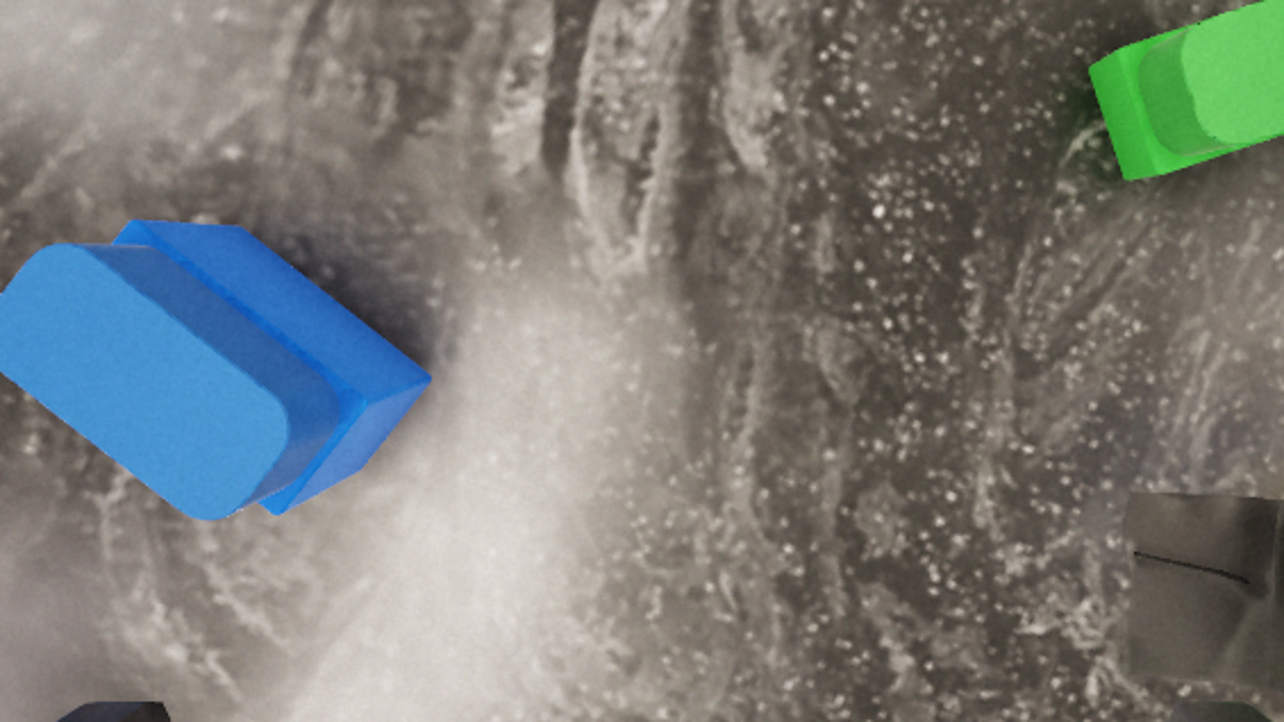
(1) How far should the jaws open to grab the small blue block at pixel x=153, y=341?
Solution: 0.074m
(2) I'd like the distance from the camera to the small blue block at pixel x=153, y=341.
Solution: 0.160m
